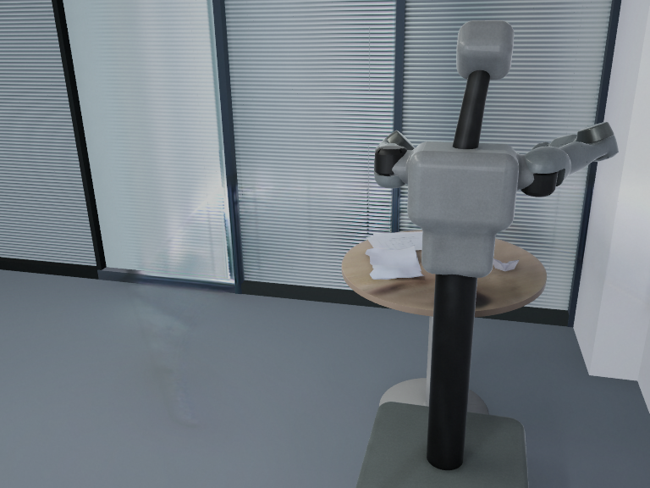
Depth to the spot at column 371, row 260, please. Measure in feet. No need to be exact. Say it as you would aloud.

nine feet

Depth to the creased sheet @ column 389, row 261, please. Measure in feet. No need to be exact. Say it as you would aloud.

nine feet

Depth to the spot at column 458, row 43, please. Measure in feet. No need to be exact. Say it as you would aloud.

six feet

Depth to the spot at column 377, row 296, please. Measure in feet. No need to be exact. Say it as you would aloud.

eight feet

Depth to the spot at column 490, row 172, please. Measure in feet. No need to be exact. Say it as you would aloud.

six feet

Depth to the spot at column 405, row 252, please. Measure in feet. No need to be exact. Say it as you would aloud.

nine feet

